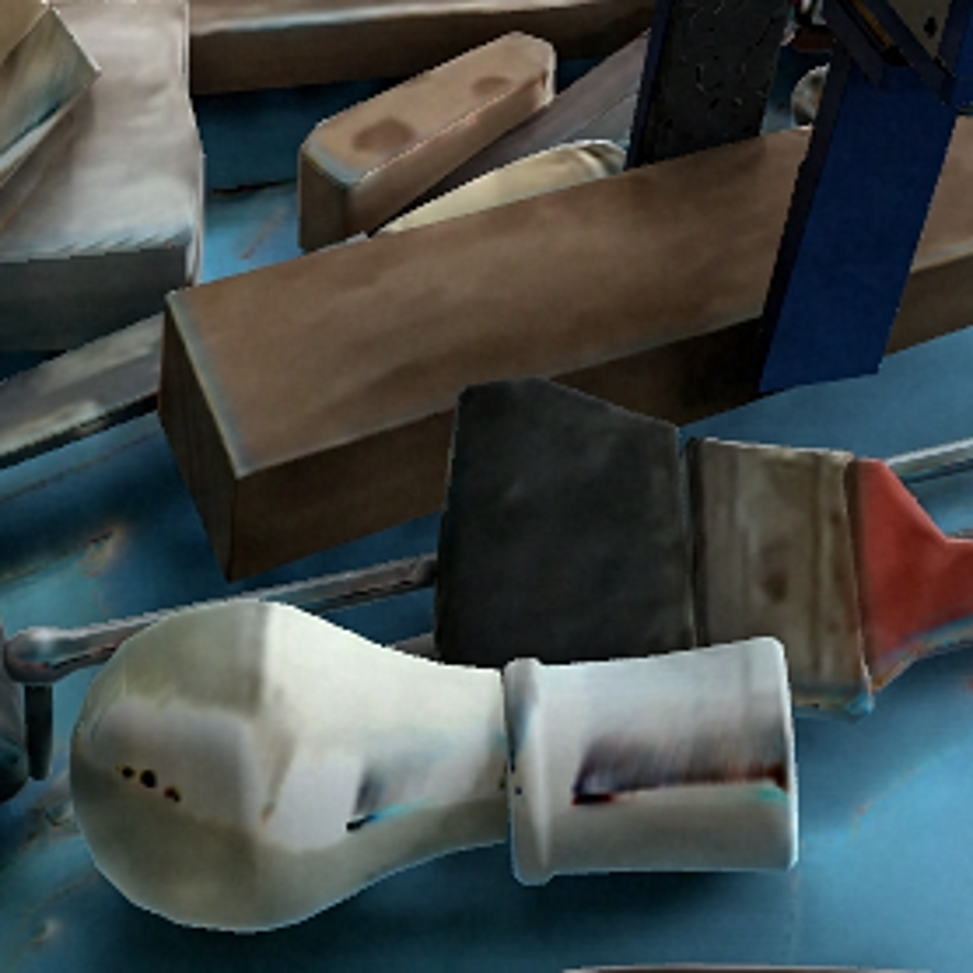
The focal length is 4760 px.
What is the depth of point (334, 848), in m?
0.805
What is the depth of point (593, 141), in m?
0.972
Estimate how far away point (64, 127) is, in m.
0.969
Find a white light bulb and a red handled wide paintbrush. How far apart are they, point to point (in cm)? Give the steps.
White light bulb: at (239, 799), depth ≈ 79.8 cm
Red handled wide paintbrush: at (614, 533), depth ≈ 85.8 cm
Gap in the image plane ≈ 7.5 cm
Depth gap = 85.8 - 79.8 = 6.0 cm
Distance = sqrt(gap in the image plane^2 + depth gap^2) = sqrt(7.5^2 + 6.0^2) = 9.6 cm
